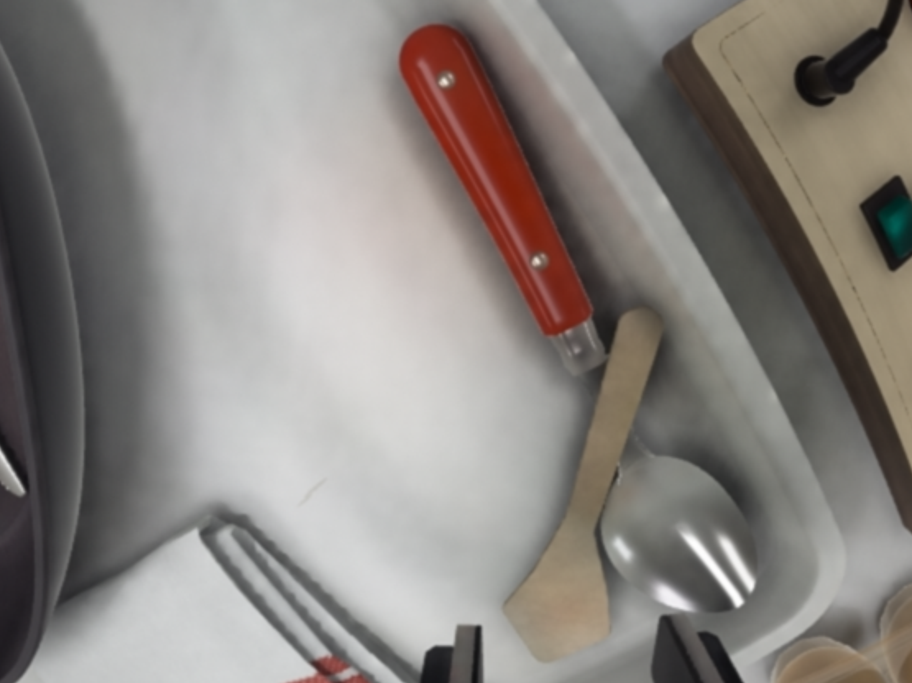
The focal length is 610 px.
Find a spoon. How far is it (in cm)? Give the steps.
Location: (454, 99)
Endpoints: (486, 227), (542, 198)
Size in pixels = sqrt((542 - 486)**2 + (227 - 198)**2) = 63 px
True size ~ 1.6 cm
Distance = focal length * true size / size in pixels = 610 * 1.6 / 63 = 15.5 cm
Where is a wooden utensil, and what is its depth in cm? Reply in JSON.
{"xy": [556, 619], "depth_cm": 17.7}
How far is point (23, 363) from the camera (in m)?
0.110
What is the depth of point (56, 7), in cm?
15.2
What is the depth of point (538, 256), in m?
0.150
